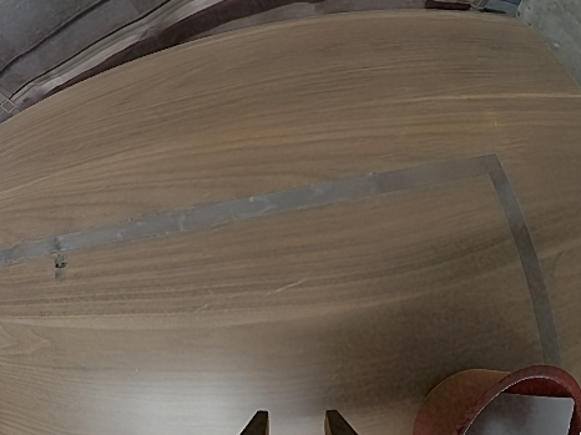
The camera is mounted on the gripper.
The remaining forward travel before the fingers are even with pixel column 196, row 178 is 17 cm.
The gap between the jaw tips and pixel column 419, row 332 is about 12 cm.
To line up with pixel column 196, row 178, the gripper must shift left.
